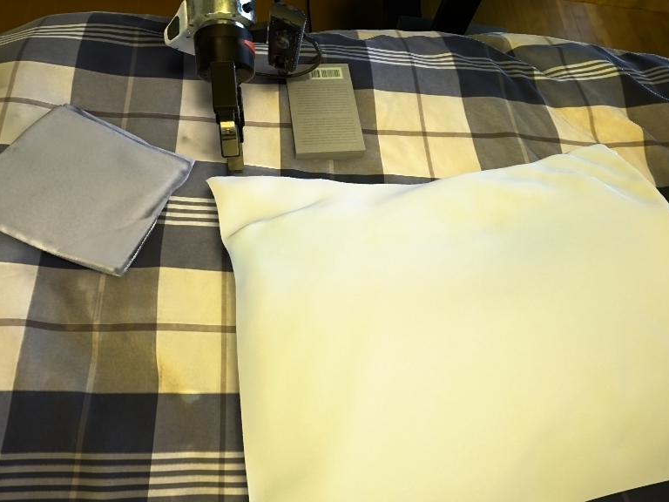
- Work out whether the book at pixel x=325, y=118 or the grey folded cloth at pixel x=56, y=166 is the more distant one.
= book
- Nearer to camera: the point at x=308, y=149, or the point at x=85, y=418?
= point at x=85, y=418
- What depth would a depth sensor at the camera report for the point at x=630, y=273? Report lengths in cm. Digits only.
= 52.7
